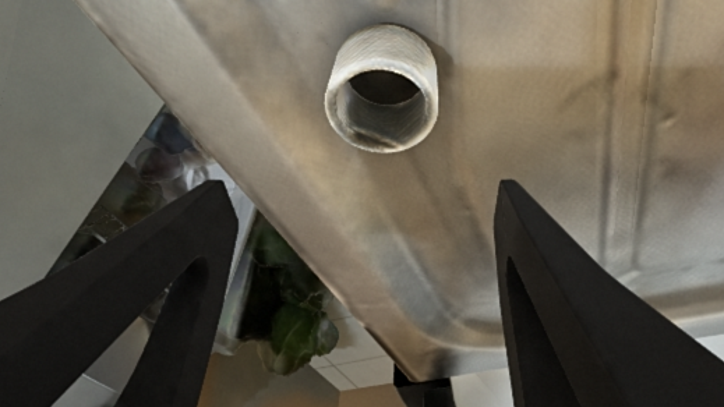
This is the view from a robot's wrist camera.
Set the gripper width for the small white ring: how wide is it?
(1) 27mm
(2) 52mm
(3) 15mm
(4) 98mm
1
